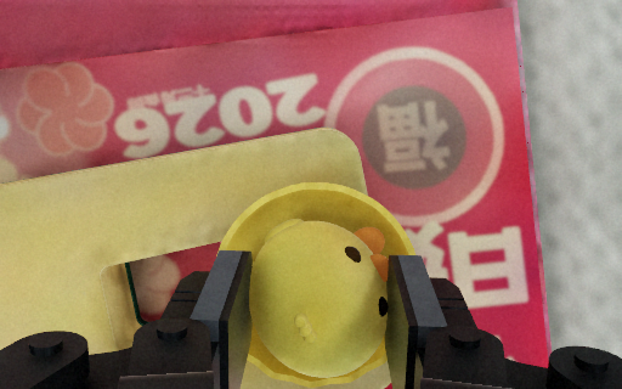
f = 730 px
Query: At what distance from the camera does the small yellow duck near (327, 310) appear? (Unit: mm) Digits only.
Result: 146
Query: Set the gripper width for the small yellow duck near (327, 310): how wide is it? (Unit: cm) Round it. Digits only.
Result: 3
